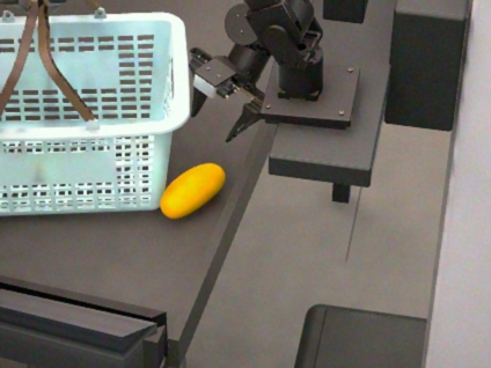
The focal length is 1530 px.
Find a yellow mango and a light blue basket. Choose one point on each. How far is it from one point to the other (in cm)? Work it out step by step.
Yellow mango: pixel (188, 189), depth ≈ 228.8 cm
Light blue basket: pixel (78, 74), depth ≈ 241.2 cm
Difference in the image plane ≈ 25.7 cm
Depth difference = 241.2 − 228.8 = 12.4 cm
Total distance = √(difference in the image plane² + depth difference²) = √(25.7² + 12.4²) = 28.5 cm
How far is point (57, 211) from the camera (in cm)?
229.0
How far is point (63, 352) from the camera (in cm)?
208.0
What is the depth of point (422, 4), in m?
2.08
